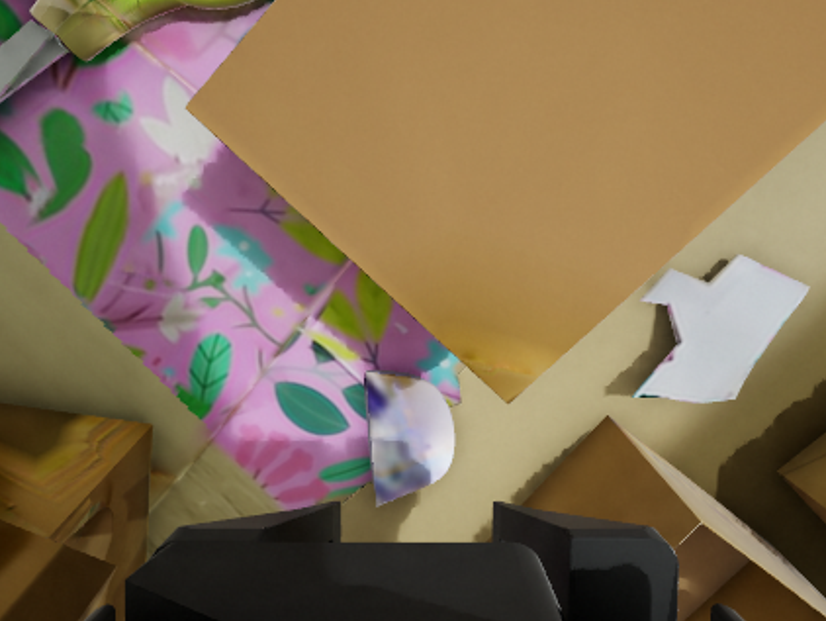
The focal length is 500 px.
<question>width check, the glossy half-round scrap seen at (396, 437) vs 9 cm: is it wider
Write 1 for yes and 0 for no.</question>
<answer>0</answer>
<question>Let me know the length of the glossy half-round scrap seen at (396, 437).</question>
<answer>5.4 cm.</answer>
